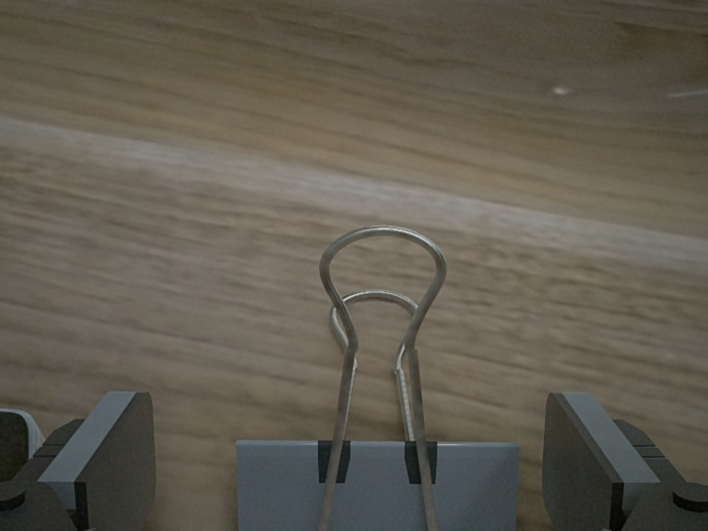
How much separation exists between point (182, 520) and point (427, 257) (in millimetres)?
83

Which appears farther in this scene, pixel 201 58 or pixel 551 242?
pixel 201 58

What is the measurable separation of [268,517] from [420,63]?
0.143 metres

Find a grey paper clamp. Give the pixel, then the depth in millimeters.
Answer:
[336, 467], 149 millimeters

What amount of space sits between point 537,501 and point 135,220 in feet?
0.384

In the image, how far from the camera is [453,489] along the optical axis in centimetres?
15.2

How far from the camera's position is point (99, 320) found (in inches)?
7.75

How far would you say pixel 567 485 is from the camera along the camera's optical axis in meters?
0.136

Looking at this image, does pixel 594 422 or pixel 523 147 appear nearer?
pixel 594 422

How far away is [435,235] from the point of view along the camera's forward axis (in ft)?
0.689

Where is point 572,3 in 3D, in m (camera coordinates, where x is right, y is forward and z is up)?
(0.067, 0.260, 0.081)

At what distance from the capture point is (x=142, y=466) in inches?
5.65

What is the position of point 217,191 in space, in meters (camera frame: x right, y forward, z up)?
(-0.035, 0.219, 0.019)

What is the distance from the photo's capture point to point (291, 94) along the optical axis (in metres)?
0.238

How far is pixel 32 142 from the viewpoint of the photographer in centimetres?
22.9

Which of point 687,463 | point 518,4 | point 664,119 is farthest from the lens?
point 518,4

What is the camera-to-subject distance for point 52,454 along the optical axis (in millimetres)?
131

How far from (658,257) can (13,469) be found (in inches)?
5.92
